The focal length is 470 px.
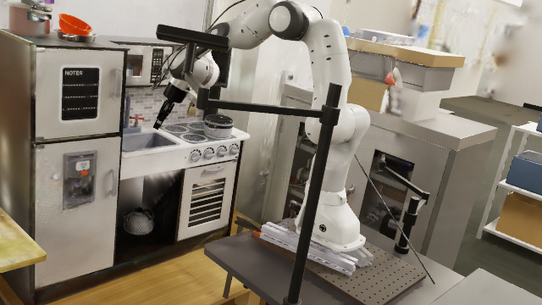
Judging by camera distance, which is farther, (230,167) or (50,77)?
(230,167)

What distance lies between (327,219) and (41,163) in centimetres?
88.6

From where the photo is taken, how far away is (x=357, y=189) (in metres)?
2.16

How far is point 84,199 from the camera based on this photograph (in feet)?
5.24

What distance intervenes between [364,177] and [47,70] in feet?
4.44

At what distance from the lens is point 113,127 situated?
1601 mm

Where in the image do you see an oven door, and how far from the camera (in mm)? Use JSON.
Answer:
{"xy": [207, 199], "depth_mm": 2072}

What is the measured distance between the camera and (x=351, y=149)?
138.6 centimetres

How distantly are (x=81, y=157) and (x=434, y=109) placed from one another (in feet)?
4.76

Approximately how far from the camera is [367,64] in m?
2.10

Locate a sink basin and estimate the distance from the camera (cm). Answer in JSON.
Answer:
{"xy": [132, 141], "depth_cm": 188.4}

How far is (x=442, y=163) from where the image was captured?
1883 mm

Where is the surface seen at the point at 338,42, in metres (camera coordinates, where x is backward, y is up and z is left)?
(-1.316, 0.304, -0.187)

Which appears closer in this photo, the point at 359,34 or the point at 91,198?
the point at 91,198

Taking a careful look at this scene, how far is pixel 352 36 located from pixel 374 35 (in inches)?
4.10

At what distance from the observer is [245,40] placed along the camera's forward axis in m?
1.46

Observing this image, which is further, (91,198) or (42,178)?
(91,198)

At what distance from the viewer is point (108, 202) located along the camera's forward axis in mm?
1672

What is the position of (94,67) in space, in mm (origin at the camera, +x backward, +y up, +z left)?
(-1483, 266, 552)
